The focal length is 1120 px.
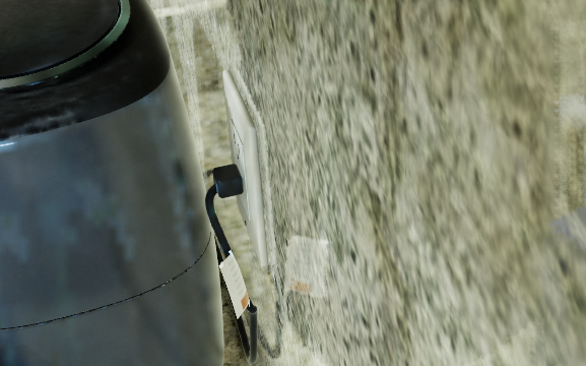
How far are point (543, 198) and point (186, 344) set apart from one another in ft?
1.883

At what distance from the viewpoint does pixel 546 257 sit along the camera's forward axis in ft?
1.005

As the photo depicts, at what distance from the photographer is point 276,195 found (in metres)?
0.707

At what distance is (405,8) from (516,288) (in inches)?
4.10

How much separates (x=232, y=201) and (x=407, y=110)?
53.4cm

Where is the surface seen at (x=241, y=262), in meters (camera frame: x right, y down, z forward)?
(-0.044, 0.068, 0.953)

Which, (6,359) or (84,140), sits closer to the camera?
(84,140)

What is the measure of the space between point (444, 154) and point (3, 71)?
17.31 inches

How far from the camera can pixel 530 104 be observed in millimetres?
295

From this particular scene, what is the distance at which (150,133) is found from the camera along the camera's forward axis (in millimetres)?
746

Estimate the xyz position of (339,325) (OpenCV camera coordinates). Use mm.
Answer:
(25, 77, 603)

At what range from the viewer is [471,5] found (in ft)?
1.048

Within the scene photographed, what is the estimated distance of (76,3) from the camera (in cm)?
79.1

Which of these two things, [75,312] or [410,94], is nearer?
[410,94]

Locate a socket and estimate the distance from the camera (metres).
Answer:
[252, 175], 0.749 metres

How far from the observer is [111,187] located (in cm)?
74.4

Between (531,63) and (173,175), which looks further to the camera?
(173,175)

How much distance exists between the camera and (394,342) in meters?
0.493
